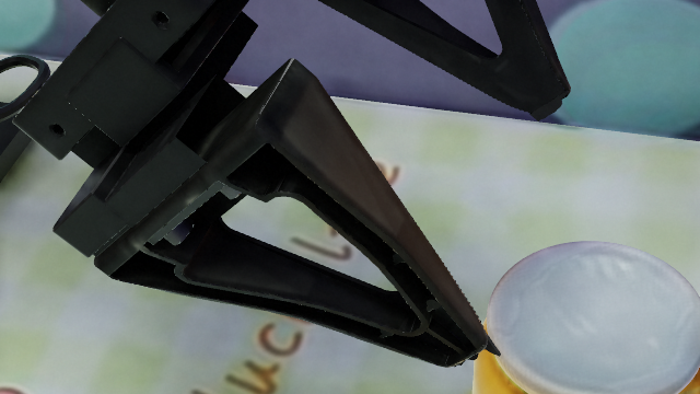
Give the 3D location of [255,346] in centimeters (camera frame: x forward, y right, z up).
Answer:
(44.0, -3.4, -5.3)

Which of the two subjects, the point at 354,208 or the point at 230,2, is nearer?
the point at 354,208

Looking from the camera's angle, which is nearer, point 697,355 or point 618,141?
point 697,355

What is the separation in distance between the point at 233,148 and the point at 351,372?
0.745 ft

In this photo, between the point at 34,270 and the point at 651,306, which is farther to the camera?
the point at 34,270

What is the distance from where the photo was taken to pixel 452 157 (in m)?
0.51

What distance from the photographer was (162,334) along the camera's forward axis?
1.467 feet

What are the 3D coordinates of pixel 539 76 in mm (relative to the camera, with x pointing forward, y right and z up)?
(312, 48, 31)

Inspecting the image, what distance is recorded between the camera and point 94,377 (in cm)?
43.5

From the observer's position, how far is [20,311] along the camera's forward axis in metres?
0.46

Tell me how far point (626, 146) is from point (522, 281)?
19.2cm

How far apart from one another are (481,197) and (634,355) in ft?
0.61

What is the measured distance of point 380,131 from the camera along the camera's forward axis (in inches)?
20.59

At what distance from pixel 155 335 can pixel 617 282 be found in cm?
18.8

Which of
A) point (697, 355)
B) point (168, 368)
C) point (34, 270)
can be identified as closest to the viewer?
point (697, 355)

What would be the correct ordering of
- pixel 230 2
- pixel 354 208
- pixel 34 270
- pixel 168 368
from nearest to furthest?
pixel 354 208 < pixel 230 2 < pixel 168 368 < pixel 34 270

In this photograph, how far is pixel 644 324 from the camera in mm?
315

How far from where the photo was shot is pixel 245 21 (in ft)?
0.92

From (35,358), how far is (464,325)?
240 mm

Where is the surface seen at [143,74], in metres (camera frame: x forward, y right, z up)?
(0.226, -0.038, 0.022)

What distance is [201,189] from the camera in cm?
22.2

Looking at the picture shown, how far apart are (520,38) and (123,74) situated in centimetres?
11.7

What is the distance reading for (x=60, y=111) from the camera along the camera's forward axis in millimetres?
242
